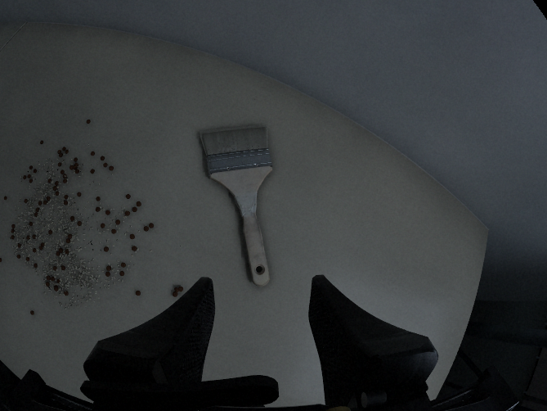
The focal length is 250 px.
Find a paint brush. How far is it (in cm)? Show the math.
Position in the image: (228, 149)
Edges: (233, 127), (254, 284)
Size in the image = sqrt((254 - 233)^2 + (284 - 127)^2) = 158 px
Physical size: about 22.7 cm
Depth = focal length * physical size / size in the image = 250 * 22.7 / 158 = 35.9 cm
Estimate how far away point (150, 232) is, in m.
0.33
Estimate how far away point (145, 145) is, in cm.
35.3
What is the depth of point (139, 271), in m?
0.32
